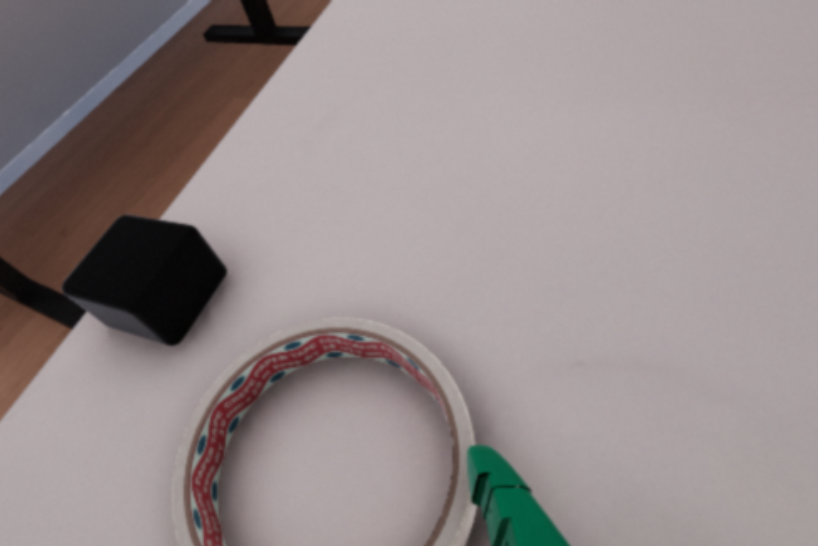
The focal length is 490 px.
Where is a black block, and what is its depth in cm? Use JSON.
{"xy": [162, 269], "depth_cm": 18.6}
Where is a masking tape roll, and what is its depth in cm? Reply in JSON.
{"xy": [191, 525], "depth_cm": 13.9}
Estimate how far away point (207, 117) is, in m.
1.733
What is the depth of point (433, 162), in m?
0.225
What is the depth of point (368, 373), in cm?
17.3
